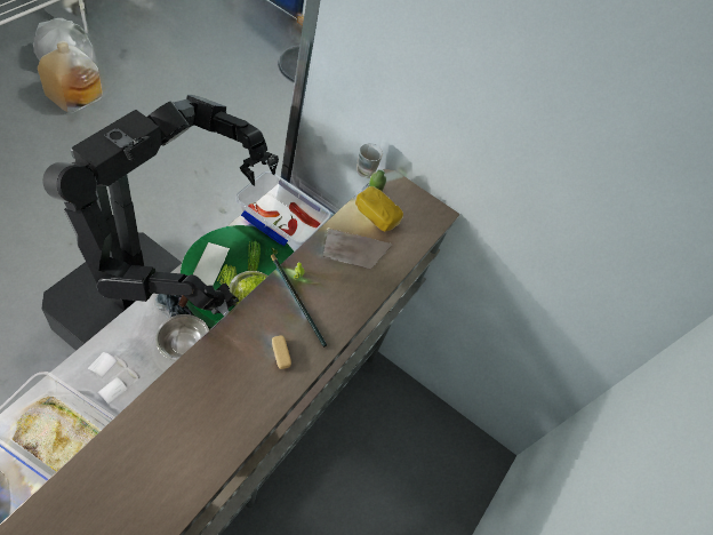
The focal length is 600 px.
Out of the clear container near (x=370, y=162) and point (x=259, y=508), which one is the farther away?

point (x=259, y=508)

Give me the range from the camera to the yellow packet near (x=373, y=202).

2.08 m

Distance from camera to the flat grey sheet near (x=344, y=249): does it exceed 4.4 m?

no

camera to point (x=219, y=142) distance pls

3.85 m

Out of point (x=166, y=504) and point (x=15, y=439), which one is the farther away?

point (x=15, y=439)

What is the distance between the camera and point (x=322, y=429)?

2.94 m

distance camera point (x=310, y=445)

2.88 m

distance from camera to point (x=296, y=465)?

2.82 m

